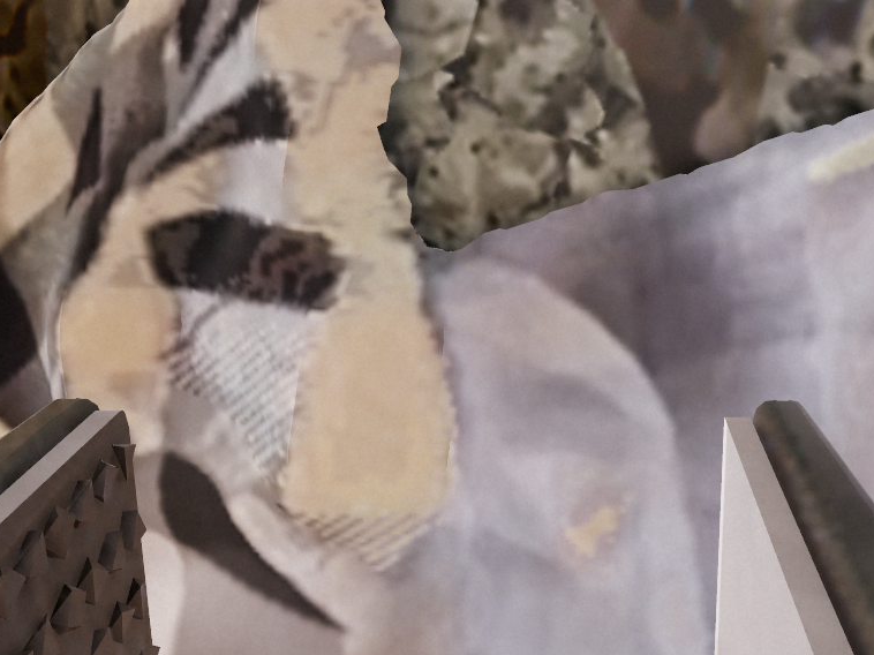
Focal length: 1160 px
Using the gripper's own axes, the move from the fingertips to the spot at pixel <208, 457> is 0.04 m to the left, 0.02 m down and 0.07 m forward.
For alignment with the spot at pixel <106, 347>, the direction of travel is left.
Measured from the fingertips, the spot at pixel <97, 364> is 0.09 m away.
